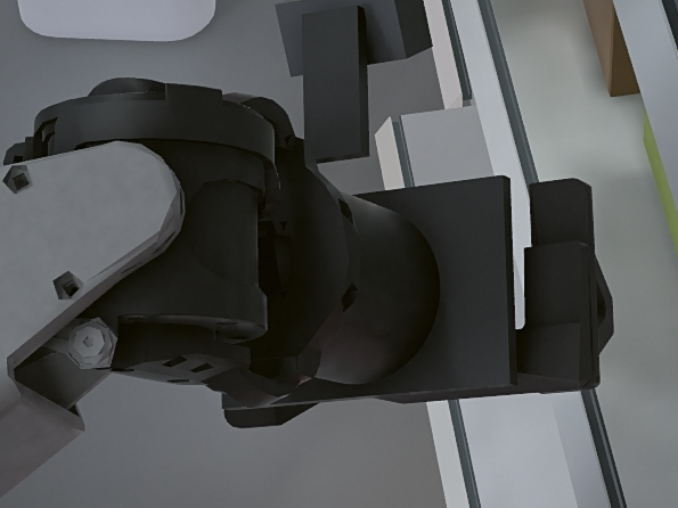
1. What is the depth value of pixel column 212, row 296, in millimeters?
Around 550 millimeters.
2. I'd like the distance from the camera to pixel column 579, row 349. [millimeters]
Around 664 millimeters.
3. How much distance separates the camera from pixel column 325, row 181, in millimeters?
Around 623 millimeters.
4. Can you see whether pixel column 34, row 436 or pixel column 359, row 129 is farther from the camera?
Pixel column 359, row 129.
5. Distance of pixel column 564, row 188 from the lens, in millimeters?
Around 685 millimeters.
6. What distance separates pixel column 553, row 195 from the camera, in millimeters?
Around 687 millimeters.
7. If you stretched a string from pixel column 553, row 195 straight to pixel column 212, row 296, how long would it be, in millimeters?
Around 172 millimeters.
